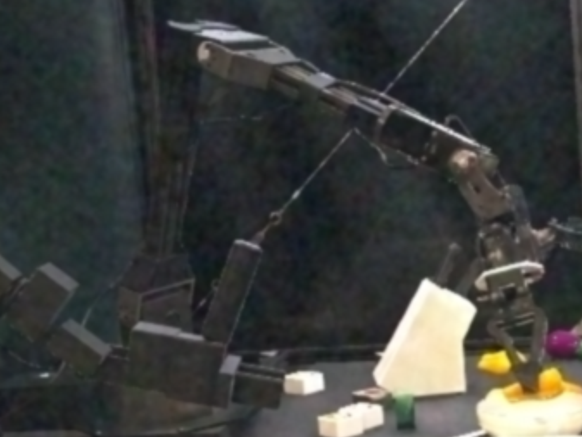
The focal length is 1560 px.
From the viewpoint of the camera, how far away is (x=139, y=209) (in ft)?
7.11

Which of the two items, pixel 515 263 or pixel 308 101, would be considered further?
pixel 308 101

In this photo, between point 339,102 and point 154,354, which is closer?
point 154,354

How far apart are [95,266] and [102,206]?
0.268 ft

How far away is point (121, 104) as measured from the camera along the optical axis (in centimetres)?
212.0

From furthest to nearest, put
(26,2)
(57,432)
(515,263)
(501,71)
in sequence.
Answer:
(501,71) > (26,2) > (57,432) > (515,263)

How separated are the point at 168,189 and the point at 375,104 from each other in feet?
0.88

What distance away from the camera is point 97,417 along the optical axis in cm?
176.0

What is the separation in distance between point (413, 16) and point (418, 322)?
0.46 m

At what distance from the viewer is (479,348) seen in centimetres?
210.2

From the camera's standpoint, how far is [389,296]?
2141mm

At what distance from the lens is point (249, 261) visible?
1.22 meters

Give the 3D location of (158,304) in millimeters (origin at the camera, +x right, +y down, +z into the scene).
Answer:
(-146, 95, 1726)

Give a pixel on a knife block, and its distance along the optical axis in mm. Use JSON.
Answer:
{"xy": [429, 342], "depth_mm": 1858}

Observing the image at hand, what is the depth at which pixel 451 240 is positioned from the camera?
211.4 centimetres

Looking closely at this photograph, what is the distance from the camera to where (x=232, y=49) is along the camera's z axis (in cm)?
161.8

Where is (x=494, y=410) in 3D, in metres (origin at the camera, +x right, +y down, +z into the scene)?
(0.202, 0.190, 1.540)

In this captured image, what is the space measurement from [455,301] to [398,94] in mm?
369
